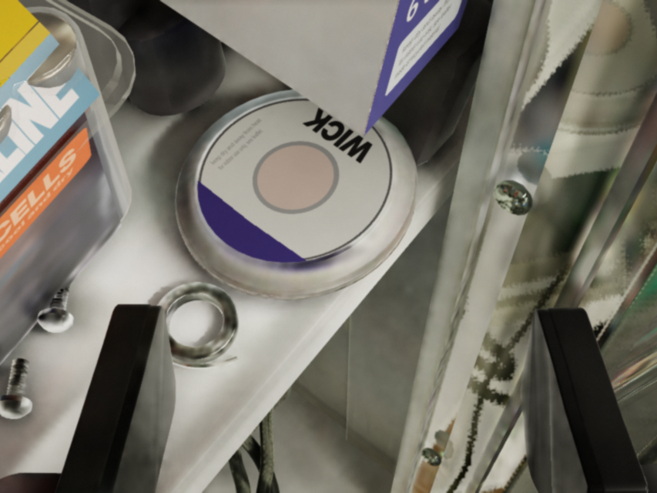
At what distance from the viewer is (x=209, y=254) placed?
6.89 inches

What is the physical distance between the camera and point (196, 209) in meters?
0.177

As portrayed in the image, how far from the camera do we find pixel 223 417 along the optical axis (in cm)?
17.1

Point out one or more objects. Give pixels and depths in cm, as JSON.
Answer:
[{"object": "round disc container", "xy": [345, 189], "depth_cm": 17.8}, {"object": "small metal ring", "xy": [180, 295], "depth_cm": 17.9}, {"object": "small screw", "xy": [5, 407], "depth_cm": 16.7}]

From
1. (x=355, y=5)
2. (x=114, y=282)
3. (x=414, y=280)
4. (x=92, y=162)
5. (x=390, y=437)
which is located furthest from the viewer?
(x=390, y=437)

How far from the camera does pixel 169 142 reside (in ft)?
0.654

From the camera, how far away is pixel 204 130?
0.659 feet

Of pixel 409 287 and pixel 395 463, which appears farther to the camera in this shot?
pixel 395 463

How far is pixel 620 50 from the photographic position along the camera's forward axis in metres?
0.132

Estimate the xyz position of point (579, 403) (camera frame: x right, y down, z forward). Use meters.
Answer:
(0.033, 0.021, 0.125)

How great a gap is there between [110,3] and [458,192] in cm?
7.6

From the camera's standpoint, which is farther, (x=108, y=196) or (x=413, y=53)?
(x=108, y=196)

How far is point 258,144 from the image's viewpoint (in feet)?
0.598

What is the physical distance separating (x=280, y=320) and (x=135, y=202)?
3.9 cm

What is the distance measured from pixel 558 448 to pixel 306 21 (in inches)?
2.73

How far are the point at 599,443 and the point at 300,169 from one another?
8.3cm

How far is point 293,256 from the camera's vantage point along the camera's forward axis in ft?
0.567

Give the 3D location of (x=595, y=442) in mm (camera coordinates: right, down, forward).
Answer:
(34, 25, 119)
